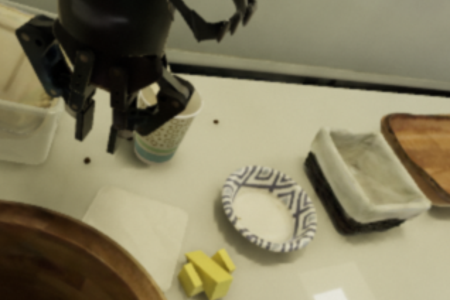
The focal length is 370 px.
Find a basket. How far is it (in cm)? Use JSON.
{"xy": [367, 181], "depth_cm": 71.1}
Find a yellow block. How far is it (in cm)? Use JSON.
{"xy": [218, 285], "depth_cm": 42.4}
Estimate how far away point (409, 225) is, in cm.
69.5
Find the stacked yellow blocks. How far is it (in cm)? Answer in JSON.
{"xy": [188, 285], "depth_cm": 43.4}
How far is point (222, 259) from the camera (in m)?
0.461
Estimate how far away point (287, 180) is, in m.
0.594
